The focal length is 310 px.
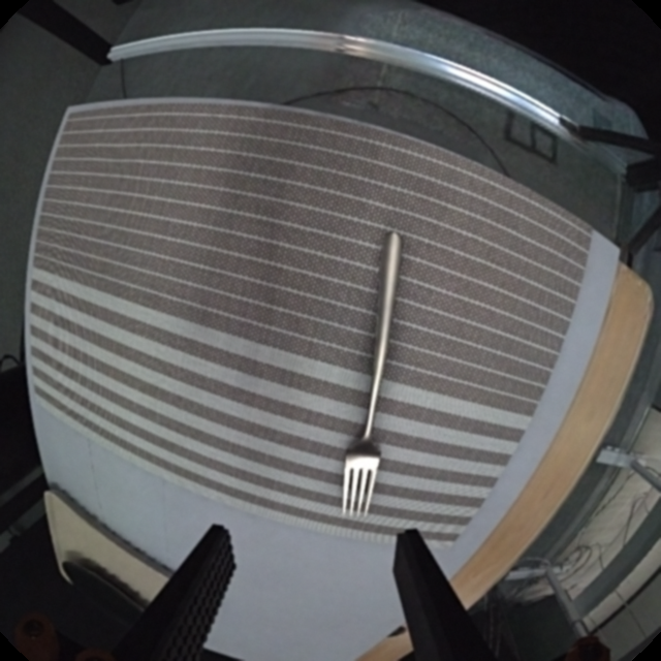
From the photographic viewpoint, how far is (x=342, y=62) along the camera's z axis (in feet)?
2.137

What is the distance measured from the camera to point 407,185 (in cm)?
16.4

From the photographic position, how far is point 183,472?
0.215 meters

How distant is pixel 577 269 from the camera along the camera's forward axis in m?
0.165

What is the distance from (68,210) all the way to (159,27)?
3.940ft

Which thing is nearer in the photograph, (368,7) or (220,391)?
(220,391)

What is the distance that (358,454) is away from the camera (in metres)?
0.197

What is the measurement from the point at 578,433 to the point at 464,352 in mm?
174

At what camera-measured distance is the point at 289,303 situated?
0.597 ft

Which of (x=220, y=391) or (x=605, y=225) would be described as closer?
(x=220, y=391)

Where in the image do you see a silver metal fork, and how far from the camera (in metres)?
(358,455), 0.198 metres

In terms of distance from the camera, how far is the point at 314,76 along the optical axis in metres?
0.667

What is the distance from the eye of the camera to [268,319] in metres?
0.185

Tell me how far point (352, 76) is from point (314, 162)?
0.794 meters

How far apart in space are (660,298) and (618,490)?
932 mm

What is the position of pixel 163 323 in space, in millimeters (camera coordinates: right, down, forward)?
(-114, -5, 190)

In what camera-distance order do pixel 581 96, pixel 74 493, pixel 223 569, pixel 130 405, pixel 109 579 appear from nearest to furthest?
pixel 223 569 < pixel 130 405 < pixel 74 493 < pixel 109 579 < pixel 581 96

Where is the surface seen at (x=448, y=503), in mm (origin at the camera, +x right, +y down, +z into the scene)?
(94, 138, 207)
